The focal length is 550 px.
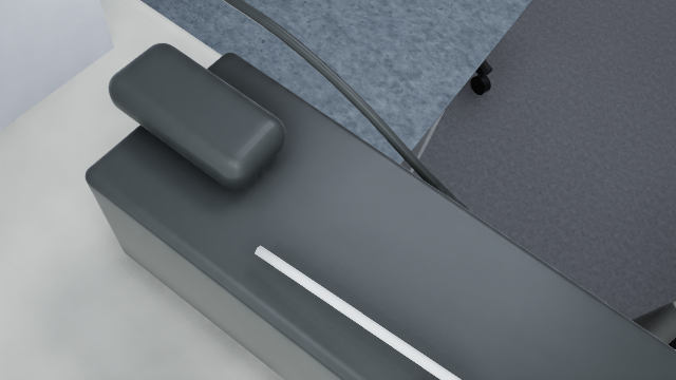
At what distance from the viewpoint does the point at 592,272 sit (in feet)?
4.483

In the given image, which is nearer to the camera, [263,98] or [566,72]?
[263,98]

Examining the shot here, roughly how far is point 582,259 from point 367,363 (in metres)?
1.405

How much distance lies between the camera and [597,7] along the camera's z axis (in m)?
1.851

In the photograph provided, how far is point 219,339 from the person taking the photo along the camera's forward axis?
170 millimetres

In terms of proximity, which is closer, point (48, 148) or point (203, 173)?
point (203, 173)

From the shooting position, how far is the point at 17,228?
178 mm

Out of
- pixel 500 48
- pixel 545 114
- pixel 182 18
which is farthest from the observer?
pixel 500 48

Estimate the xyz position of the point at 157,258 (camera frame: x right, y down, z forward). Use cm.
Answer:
(-4.9, 1.8, 14.9)

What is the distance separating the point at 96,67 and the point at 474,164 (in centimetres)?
134.2

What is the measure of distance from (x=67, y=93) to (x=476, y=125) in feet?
4.683

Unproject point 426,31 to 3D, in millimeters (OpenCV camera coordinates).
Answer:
(102, -184, 636)

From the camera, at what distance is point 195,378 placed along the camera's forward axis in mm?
164

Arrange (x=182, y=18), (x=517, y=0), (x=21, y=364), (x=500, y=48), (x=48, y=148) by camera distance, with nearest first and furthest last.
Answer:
1. (x=21, y=364)
2. (x=48, y=148)
3. (x=182, y=18)
4. (x=517, y=0)
5. (x=500, y=48)

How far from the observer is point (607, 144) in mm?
1573

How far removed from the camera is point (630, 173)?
153.3cm

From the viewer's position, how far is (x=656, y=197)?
150.6 centimetres

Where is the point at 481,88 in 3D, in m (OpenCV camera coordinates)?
(0.407, -0.289, 1.562)

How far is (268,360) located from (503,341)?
2.62 inches

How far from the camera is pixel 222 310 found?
147 mm

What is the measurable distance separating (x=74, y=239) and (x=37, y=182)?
0.026 meters

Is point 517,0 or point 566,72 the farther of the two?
point 566,72

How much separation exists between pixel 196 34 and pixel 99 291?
464 millimetres
